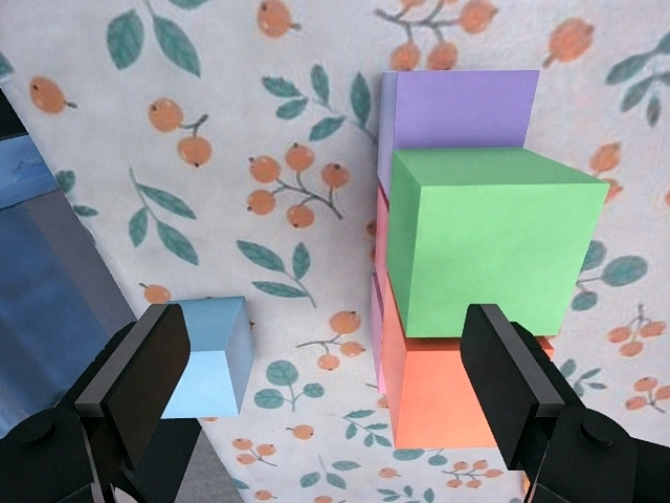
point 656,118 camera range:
25.3 cm
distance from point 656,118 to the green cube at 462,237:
22.7 cm
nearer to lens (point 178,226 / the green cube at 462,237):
the green cube at 462,237
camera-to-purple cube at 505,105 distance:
18.4 cm
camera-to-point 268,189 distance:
27.7 cm
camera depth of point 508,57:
23.6 cm
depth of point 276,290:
32.0 cm
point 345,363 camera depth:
35.8 cm
